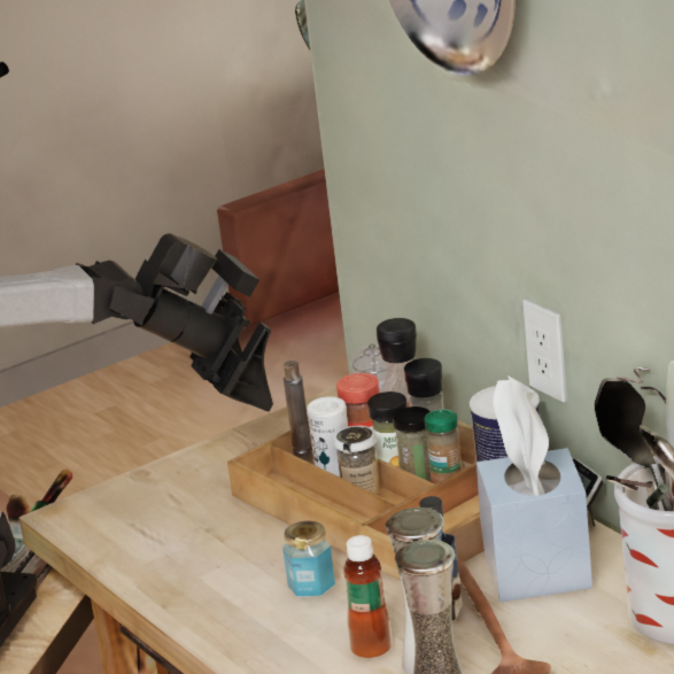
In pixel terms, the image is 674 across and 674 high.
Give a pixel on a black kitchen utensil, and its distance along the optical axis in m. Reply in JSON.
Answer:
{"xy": [627, 413], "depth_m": 2.615}

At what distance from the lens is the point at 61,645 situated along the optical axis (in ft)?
9.710

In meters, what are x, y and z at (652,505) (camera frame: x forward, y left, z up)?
(2.530, -0.348, -0.186)

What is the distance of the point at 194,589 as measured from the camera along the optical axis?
9.241ft

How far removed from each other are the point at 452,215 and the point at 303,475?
0.392 metres

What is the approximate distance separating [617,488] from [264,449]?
0.611m

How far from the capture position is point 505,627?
2665 millimetres

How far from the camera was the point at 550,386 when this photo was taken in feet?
9.360

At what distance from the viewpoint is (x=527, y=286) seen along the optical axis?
283.3cm

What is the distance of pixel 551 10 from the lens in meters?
2.602

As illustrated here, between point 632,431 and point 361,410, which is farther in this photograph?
point 361,410

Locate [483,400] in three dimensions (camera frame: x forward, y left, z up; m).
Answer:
(2.862, -0.183, -0.079)

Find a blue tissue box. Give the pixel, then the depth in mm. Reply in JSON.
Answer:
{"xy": [551, 533], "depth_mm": 2681}

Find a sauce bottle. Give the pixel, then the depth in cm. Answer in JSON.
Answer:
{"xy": [374, 632], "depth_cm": 262.0}

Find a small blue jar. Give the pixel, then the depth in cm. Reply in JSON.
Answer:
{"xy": [316, 570], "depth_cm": 275.1}

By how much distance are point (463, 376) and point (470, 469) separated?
17.0 cm

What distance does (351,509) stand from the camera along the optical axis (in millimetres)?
2929

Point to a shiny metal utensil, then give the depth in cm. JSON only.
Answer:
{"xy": [668, 463], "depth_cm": 242.4}

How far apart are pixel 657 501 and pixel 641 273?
274 millimetres

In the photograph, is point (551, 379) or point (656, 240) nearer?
point (656, 240)

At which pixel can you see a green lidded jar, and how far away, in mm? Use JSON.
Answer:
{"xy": [447, 454], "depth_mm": 2889}

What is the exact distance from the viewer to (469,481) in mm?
2913
